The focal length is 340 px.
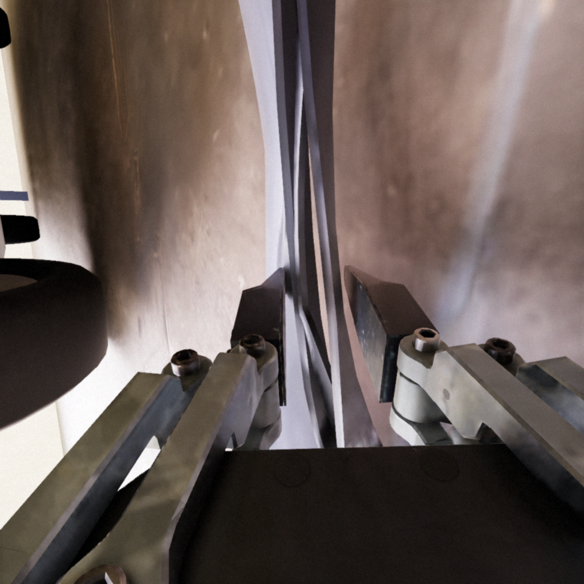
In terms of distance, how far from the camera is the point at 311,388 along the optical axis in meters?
0.123

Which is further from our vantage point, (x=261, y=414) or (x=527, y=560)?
(x=261, y=414)

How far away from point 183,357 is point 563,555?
0.199ft

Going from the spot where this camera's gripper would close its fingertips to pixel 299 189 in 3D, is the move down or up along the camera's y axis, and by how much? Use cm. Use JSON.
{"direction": "up", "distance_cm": 2.5}

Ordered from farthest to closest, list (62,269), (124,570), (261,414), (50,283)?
(62,269) > (50,283) > (261,414) > (124,570)

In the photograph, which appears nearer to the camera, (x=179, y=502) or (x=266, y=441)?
(x=179, y=502)

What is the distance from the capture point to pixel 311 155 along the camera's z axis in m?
0.104

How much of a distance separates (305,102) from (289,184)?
0.024 m

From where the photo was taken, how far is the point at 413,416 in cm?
7.3

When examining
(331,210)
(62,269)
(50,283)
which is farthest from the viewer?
(62,269)

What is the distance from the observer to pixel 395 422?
78 millimetres

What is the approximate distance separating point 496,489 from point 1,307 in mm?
607

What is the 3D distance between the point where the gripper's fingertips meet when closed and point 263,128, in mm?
75

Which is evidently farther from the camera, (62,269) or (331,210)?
(62,269)

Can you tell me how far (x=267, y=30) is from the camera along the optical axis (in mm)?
128

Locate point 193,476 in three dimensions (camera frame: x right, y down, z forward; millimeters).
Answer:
(-11, 21, 39)

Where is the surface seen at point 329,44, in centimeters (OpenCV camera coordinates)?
(1.2, -7.9, 10.9)

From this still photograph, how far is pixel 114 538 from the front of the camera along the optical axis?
0.033 meters

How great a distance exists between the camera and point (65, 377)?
1.837 feet

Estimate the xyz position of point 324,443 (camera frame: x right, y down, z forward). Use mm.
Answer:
(11, 54, 122)

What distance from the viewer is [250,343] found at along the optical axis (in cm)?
7.1

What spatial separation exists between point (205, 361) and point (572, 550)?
5.9cm

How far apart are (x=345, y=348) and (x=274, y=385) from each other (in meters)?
0.057

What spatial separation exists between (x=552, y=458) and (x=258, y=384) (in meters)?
0.044

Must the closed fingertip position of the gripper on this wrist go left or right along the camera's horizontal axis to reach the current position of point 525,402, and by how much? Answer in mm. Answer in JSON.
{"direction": "right", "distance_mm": 23}

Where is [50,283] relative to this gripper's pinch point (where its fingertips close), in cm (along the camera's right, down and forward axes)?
(-42.3, -0.7, 45.2)

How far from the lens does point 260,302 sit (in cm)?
9.3
